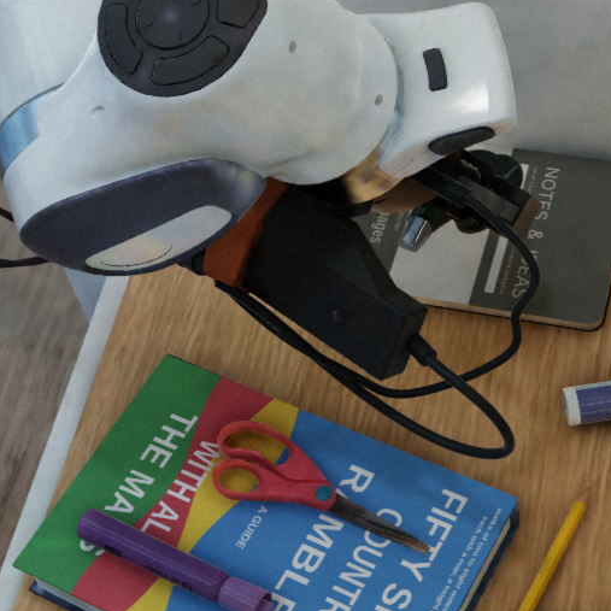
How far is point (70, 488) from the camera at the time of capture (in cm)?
92.9

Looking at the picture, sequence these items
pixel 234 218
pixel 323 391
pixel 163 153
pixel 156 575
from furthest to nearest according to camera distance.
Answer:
1. pixel 323 391
2. pixel 156 575
3. pixel 234 218
4. pixel 163 153

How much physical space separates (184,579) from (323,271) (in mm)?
197

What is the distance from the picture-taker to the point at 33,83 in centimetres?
70.4

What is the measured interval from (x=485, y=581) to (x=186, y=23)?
0.395 meters

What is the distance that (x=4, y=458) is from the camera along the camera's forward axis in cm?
186.9

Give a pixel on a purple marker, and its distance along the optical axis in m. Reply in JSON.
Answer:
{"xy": [129, 541], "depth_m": 0.885}

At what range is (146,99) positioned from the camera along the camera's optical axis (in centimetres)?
64.1

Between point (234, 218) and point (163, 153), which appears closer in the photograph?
point (163, 153)

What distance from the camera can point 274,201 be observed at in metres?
0.803

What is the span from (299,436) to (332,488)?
0.045 m

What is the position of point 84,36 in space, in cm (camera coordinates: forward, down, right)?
(70.6, -11.9, -9.8)

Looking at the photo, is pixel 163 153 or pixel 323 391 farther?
pixel 323 391

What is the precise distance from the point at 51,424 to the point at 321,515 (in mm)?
1037

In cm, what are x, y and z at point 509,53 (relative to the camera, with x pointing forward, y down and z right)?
(97.9, -15.6, 12.7)

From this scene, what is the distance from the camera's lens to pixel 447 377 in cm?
76.1

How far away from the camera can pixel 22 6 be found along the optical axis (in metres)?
0.714

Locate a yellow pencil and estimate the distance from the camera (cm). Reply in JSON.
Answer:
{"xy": [542, 573], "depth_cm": 88.2}

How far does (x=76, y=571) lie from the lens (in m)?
0.896

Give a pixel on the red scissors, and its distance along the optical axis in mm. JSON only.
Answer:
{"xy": [291, 482], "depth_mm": 900}
